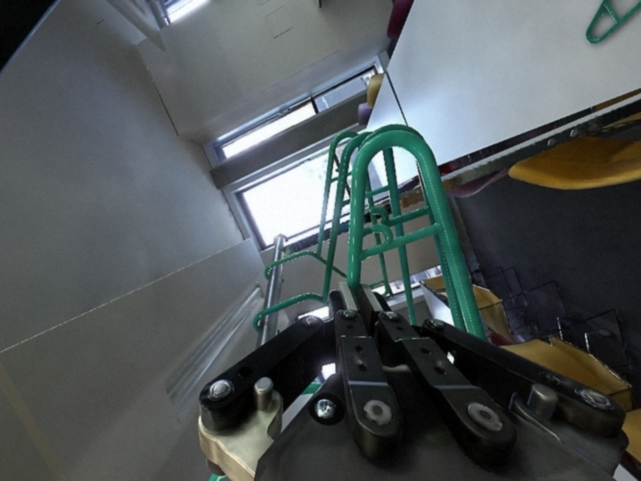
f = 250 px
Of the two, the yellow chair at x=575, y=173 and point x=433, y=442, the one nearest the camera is point x=433, y=442.
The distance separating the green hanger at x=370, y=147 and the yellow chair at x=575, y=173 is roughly one hundred ten centimetres.
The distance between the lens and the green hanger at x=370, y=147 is fourteen centimetres.
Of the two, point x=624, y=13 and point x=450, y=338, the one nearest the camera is point x=450, y=338.
